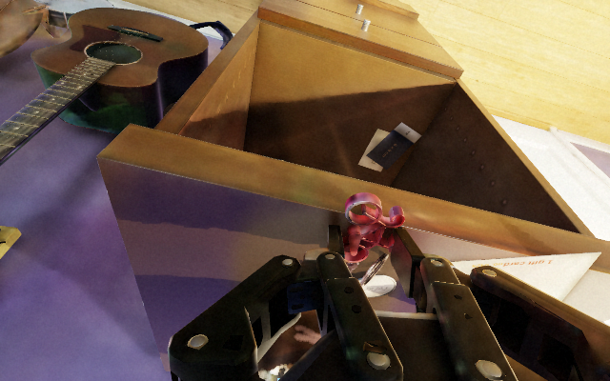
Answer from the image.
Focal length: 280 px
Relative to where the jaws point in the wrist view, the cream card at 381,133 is 0.03 metres up.
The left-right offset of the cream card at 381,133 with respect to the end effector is 0.08 metres right.
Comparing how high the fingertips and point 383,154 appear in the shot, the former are lower.
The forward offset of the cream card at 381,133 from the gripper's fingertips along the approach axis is 0.41 metres.
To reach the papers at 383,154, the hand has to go right.
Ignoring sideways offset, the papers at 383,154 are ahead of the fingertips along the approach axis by 0.43 metres.
